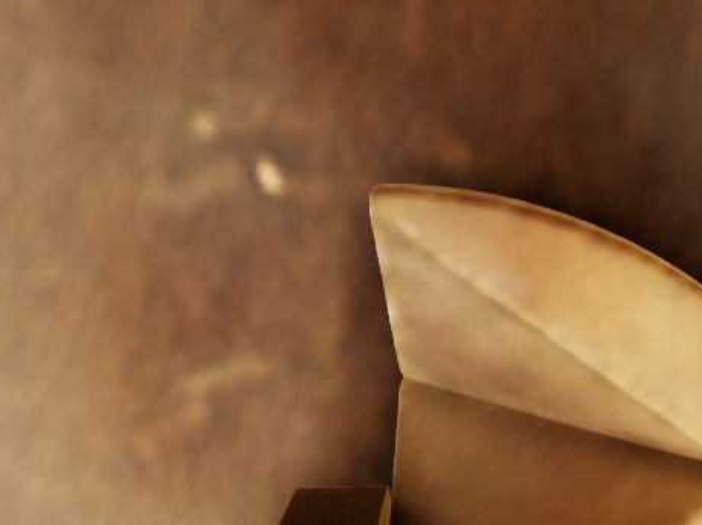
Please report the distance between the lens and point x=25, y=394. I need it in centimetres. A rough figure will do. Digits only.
13
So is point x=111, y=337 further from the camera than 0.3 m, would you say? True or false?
false
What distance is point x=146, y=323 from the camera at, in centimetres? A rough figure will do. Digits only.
12
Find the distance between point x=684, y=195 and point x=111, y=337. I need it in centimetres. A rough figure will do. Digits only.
4
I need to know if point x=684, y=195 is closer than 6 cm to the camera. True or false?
false
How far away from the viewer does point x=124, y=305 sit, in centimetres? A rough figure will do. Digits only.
12
